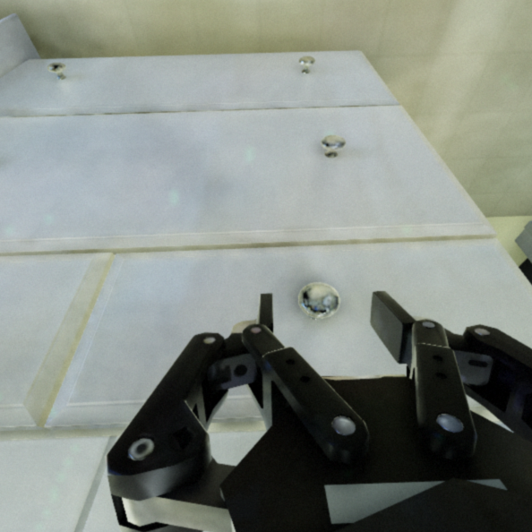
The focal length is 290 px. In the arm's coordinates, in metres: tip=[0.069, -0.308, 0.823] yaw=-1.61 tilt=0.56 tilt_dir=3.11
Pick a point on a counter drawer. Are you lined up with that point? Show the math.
Counter drawer: at (11, 201)
Spot straight below the gripper: (272, 9)
Gap right in the picture ≈ -0.316 m
Gap up in the picture ≈ -0.060 m
Picture right, in the arm's axes = (cos(yaw), sin(yaw)) = (cos(-1.61), sin(-1.61)) = (-0.039, -0.999)
Picture up, in the arm's axes = (-sin(yaw), cos(yaw)) = (0.999, -0.039)
Move = gap right · picture right + gap up · picture up = -0.316 · (-0.039, -0.999) + (-0.060) · (0.999, -0.039) = (-0.048, 0.318) m
Target = tip + move = (0.069, -0.308) + (-0.048, 0.318) = (0.021, 0.010) m
Length of the move = √((-0.048)² + 0.318²) = 0.322 m
Lined up (within 0.02 m)? 0.322 ≥ 0.02, so no
